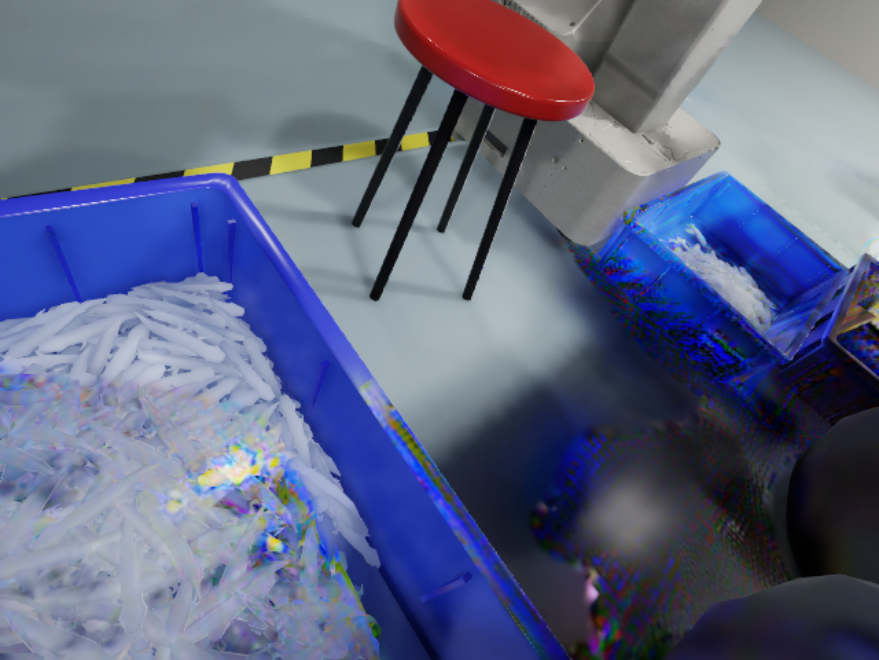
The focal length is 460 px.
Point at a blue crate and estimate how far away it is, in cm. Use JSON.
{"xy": [734, 228], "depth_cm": 133.8}
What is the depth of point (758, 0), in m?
0.87
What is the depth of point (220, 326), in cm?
43.8
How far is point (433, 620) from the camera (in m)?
0.37
